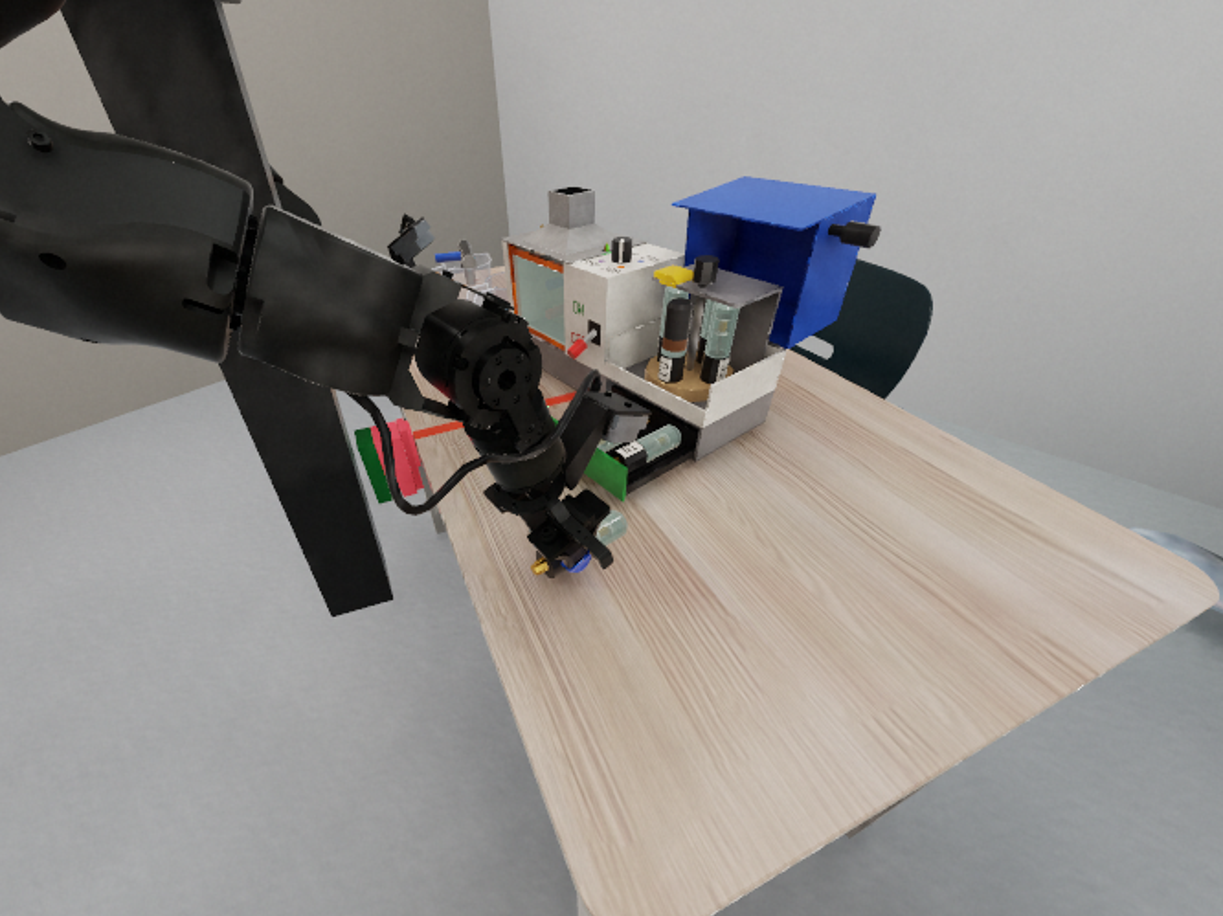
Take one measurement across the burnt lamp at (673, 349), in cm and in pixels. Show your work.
Physical size ≈ 9.3 cm
Edges: (669, 383), (681, 297)
Apparent size = √((681 − 669)² + (383 − 297)²) = 87 px
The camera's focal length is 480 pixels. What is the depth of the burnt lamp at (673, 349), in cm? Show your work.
Distance from the camera = focal length × physical size ÷ apparent size = 480 × 9.3 ÷ 87 = 51.3 cm
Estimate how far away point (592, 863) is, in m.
0.288
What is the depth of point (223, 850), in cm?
92.6
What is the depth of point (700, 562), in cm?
45.8
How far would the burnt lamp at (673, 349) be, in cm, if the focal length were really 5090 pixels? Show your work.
Distance from the camera = focal length × physical size ÷ apparent size = 5090 × 9.3 ÷ 87 = 544.1 cm
